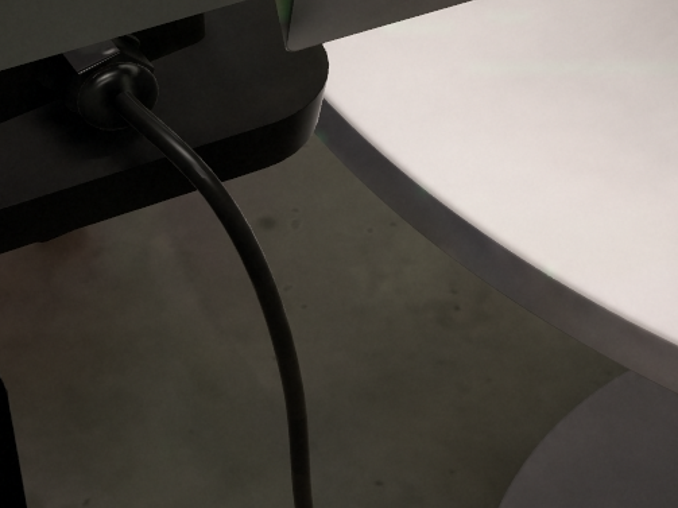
Need depth of pixel <152, 16> from the camera. Reply in plain English. Answer: It's about 0.321 m away.
Can you measure pixel <551, 495> to pixel <152, 16>? Reply in plain English. Answer: Estimated: 1.294 m.
Who is nearer to the camera, pixel <657, 58> or pixel <188, 216>? Reply in plain English. Answer: Pixel <657, 58> is closer to the camera.
